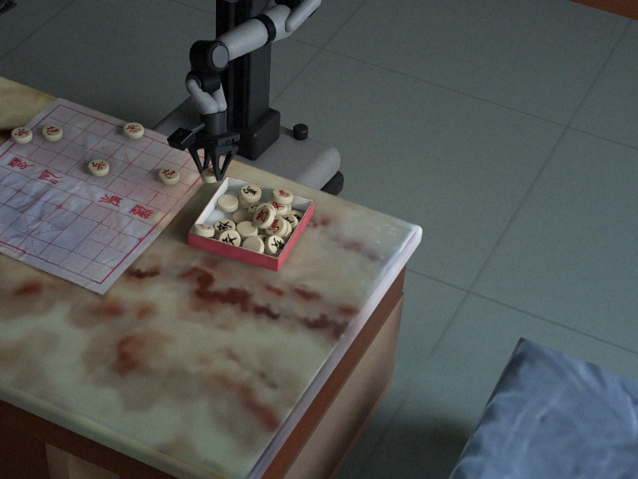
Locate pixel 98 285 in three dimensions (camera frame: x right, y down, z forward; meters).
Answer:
(-0.433, 0.090, 2.647)

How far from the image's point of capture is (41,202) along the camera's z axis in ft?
9.266

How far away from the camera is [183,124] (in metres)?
3.523

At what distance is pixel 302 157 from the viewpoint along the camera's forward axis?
3.447 m

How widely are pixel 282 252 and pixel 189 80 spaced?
39.8 cm

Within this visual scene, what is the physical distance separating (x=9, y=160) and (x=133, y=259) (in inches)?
16.63

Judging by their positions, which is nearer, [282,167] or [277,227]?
[277,227]

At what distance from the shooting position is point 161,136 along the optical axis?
9.900ft

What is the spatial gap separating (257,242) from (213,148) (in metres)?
0.213

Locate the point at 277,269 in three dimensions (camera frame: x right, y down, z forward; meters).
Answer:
(-0.083, 0.061, 2.708)

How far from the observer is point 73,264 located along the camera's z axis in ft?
8.822

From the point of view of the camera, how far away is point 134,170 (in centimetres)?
292.3

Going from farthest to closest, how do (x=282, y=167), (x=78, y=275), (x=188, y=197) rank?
(x=282, y=167) > (x=188, y=197) > (x=78, y=275)

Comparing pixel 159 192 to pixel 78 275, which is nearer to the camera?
pixel 78 275

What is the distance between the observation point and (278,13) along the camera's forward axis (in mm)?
2838

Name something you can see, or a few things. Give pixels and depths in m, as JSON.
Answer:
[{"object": "red box", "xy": [259, 259], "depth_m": 2.708}]

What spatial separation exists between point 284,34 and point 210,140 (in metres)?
0.277

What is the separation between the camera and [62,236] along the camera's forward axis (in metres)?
2.748
